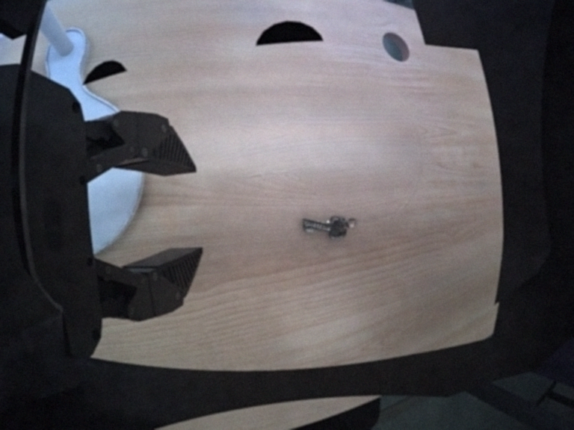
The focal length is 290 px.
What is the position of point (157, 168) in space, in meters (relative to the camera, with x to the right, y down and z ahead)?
(-0.079, -0.028, 0.165)

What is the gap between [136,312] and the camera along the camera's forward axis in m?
0.12

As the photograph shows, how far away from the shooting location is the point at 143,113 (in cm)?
13.2

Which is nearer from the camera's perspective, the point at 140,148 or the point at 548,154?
the point at 548,154

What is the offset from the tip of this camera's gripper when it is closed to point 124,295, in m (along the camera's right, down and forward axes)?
(0.001, 0.040, -0.090)

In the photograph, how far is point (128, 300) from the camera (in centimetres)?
11.4

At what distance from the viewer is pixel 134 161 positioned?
137mm

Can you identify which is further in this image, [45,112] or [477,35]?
[45,112]

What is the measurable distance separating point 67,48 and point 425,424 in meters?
1.99

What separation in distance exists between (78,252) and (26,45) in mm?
63

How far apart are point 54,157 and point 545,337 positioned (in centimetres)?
9.4

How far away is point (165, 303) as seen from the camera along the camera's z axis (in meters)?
0.14

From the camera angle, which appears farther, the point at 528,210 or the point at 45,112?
the point at 45,112

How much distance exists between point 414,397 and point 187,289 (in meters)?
1.48

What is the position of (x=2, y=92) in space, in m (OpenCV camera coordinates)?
(-0.065, -0.028, 0.040)

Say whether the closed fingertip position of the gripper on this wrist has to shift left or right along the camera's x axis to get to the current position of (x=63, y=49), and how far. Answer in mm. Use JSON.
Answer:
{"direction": "left", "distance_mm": 158}

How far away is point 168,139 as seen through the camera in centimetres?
16.0

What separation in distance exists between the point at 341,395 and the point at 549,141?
0.02 m

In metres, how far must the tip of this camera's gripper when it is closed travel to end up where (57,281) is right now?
0.15

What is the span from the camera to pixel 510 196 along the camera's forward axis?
1.5 centimetres

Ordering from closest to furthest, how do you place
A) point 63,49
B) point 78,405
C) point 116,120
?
point 78,405 < point 116,120 < point 63,49

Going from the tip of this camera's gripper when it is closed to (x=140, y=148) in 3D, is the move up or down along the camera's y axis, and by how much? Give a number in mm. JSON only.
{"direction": "up", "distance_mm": 30}

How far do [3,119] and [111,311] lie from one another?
0.286 feet

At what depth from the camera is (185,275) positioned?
17.3 cm

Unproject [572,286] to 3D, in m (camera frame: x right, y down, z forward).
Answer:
(0.016, 0.004, 0.011)

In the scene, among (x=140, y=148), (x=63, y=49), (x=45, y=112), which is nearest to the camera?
(x=45, y=112)

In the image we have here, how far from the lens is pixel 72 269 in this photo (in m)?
0.07
